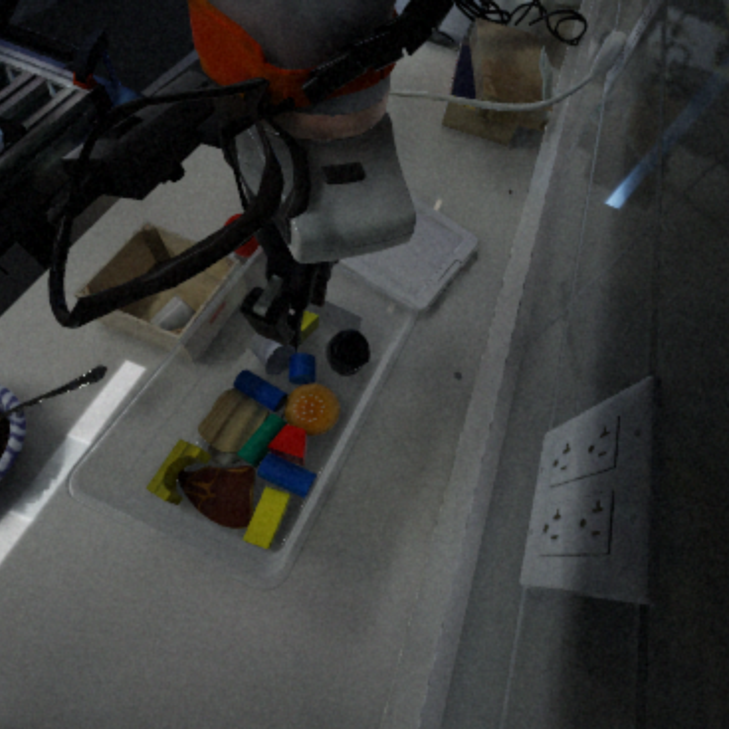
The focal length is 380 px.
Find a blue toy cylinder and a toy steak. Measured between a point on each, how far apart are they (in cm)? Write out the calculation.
Blue toy cylinder: at (290, 476), depth ≈ 42.8 cm
Toy steak: at (236, 506), depth ≈ 42.4 cm
Gap across the image ≈ 6.6 cm
Depth gap = 42.8 - 42.4 = 0.4 cm
Straight-line distance = sqrt(gap across the image^2 + depth gap^2) = sqrt(6.6^2 + 0.4^2) = 6.6 cm
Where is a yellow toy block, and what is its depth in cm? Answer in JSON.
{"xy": [270, 508], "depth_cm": 42.2}
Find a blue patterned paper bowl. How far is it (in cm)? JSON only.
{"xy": [12, 424], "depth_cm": 39.3}
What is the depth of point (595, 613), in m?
0.19
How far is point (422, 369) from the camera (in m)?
0.55
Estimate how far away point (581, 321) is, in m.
0.34
